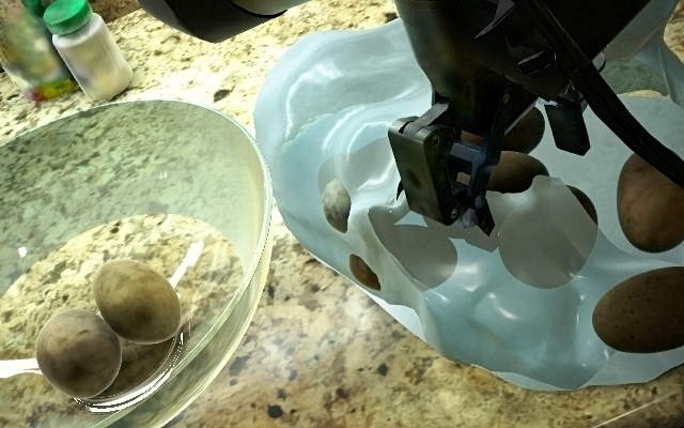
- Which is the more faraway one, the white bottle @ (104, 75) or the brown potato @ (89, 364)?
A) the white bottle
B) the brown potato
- A) the white bottle
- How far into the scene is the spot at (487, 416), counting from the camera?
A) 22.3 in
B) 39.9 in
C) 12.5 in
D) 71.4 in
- A) 22.3 in
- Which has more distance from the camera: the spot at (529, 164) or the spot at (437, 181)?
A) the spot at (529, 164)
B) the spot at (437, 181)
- A) the spot at (529, 164)
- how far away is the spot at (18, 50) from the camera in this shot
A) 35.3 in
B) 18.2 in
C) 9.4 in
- A) 35.3 in
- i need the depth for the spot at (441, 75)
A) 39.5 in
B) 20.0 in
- B) 20.0 in
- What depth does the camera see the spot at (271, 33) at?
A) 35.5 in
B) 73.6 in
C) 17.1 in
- A) 35.5 in
